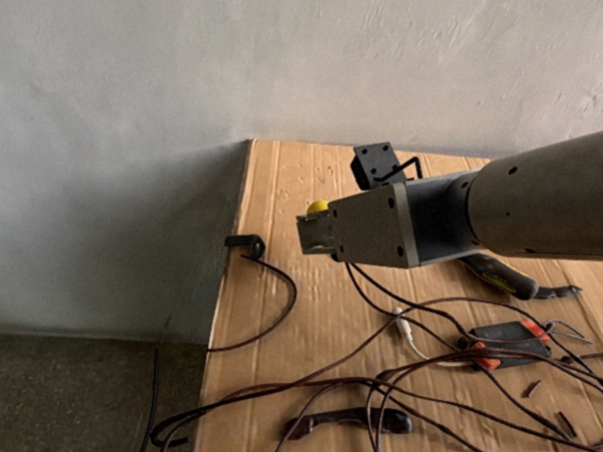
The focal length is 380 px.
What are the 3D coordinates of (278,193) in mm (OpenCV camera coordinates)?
(-30, -41, 475)

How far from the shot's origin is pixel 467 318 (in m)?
0.381

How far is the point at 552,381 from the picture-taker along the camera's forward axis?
0.347m

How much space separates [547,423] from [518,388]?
4.3 cm

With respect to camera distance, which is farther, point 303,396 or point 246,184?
point 246,184

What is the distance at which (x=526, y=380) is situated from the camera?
34.4 centimetres

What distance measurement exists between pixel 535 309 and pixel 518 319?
2.6 cm

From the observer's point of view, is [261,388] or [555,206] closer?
[555,206]

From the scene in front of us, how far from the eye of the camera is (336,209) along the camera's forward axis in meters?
0.240

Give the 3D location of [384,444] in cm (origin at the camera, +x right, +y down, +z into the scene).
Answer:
(6.3, 16.7, 29.4)

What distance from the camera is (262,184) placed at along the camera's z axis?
48.4 centimetres

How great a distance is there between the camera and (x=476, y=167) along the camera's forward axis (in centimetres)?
55.6

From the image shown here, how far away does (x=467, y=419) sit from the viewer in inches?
12.39

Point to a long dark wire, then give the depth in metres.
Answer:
[161,424], 0.271 metres

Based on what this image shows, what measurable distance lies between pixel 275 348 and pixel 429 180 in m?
0.217

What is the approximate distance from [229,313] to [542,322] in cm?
30.4

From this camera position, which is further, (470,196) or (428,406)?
(428,406)

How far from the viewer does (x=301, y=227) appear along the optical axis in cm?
29.9
